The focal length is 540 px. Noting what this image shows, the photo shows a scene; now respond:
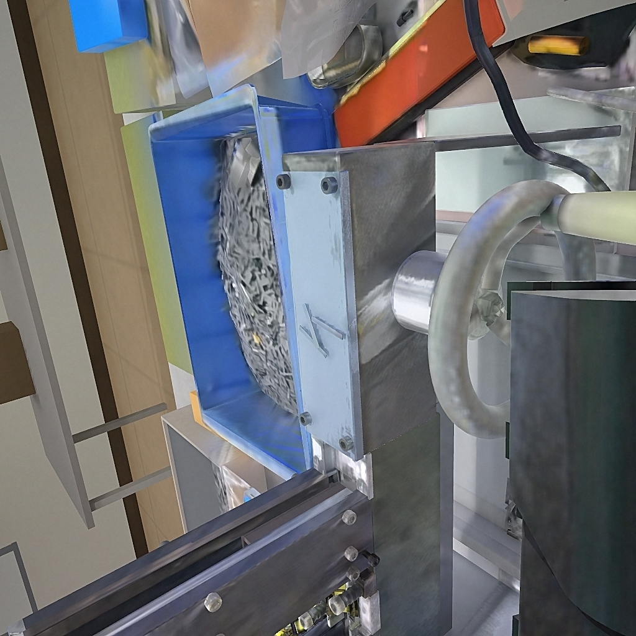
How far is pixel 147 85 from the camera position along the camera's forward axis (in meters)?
0.65

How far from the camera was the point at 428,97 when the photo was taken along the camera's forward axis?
377 mm

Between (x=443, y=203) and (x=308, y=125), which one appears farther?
(x=308, y=125)

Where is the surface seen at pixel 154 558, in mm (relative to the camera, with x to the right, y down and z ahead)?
(-79, 116, 258)

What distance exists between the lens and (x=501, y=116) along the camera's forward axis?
336 millimetres

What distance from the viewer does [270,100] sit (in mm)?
456

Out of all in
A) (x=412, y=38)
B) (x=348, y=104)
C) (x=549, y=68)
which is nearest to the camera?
(x=549, y=68)

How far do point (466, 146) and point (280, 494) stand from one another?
0.21 m

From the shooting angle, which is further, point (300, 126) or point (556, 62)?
point (300, 126)

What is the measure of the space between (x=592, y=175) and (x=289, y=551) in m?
0.24

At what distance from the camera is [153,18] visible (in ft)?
1.93

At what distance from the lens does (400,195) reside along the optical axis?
256 mm

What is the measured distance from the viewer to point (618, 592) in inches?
1.43

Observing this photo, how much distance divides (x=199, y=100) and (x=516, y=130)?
0.46 metres

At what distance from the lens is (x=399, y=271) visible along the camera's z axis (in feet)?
0.87

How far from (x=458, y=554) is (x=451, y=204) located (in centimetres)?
30.2

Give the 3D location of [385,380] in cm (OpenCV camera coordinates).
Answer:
(3.5, 3.2, 27.8)
